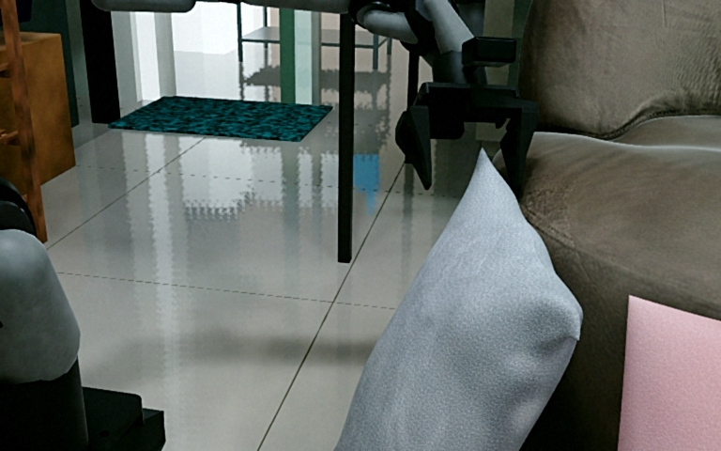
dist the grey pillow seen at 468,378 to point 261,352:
0.67 m
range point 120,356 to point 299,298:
0.33 m
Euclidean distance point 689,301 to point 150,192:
1.51 m
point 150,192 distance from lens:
1.93 m
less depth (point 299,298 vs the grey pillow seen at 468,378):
the grey pillow seen at 468,378
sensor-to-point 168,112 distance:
2.60 m
